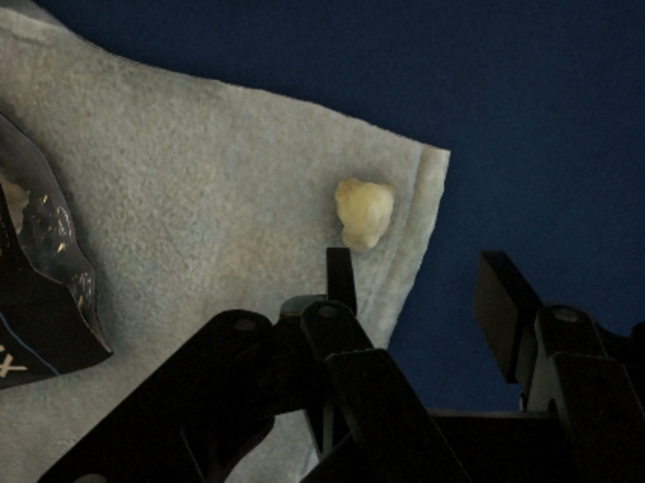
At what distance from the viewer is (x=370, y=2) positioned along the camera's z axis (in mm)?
187

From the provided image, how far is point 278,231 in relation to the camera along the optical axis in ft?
0.702

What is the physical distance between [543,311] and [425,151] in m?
0.089

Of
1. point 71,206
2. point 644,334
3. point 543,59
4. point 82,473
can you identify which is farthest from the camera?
point 71,206

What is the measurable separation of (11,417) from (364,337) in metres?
0.214

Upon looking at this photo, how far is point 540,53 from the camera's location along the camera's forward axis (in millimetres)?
190

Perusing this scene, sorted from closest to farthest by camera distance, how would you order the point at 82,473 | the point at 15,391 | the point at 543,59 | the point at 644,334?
1. the point at 82,473
2. the point at 644,334
3. the point at 543,59
4. the point at 15,391

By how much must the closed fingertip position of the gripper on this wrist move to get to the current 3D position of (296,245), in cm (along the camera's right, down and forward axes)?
(-3.7, -1.0, 4.3)

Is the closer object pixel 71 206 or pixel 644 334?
pixel 644 334

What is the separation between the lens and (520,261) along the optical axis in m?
0.217

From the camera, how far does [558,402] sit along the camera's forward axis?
9.8 cm

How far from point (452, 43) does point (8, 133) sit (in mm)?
157

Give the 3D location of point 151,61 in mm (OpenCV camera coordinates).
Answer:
(-61, -64, 198)

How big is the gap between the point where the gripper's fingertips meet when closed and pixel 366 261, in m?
0.045

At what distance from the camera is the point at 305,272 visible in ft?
0.718

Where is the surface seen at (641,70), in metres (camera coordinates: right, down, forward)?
(0.106, -0.057, 0.190)

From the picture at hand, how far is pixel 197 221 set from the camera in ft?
0.702

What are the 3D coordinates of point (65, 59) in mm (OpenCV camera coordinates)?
(-91, -65, 196)

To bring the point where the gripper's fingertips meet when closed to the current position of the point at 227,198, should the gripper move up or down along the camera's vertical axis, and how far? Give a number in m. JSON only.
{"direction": "up", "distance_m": 0.027}

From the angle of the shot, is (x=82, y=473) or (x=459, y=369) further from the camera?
(x=459, y=369)

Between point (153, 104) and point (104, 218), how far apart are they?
5.0 centimetres

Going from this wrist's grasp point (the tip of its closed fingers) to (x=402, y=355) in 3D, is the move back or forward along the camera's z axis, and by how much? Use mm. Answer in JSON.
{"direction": "forward", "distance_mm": 61}

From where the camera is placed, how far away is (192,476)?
80mm

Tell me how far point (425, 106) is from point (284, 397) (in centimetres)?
12.0

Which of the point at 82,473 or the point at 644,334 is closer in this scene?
the point at 82,473

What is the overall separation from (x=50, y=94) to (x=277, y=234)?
9.7 cm

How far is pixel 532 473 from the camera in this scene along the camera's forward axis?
8.5 centimetres
